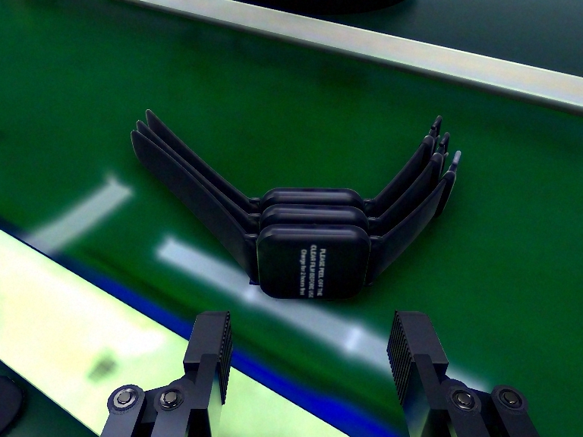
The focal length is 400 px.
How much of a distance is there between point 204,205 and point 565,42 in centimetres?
34.7

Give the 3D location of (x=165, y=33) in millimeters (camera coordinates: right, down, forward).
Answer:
(-112, -164, 355)

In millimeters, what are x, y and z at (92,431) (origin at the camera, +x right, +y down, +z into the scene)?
(-65, 70, 132)

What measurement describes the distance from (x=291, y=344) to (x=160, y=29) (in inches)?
12.66

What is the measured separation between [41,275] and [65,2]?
360mm

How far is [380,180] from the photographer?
0.724 ft

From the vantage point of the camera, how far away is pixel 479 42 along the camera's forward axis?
0.339 m

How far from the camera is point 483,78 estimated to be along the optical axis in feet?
0.942

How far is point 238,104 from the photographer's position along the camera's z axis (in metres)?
0.274

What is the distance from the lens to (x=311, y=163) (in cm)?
23.1

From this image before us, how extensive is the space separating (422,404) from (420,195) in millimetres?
118

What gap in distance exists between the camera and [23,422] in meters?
0.134

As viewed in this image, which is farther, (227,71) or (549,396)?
(227,71)

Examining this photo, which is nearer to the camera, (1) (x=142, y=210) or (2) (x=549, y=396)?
(2) (x=549, y=396)

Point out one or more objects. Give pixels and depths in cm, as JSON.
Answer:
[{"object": "black smartwatch", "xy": [342, 255], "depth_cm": 14.6}]

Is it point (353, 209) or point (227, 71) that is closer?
point (353, 209)

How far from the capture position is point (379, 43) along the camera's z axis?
1.072 ft

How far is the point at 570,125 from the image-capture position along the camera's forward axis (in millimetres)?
258
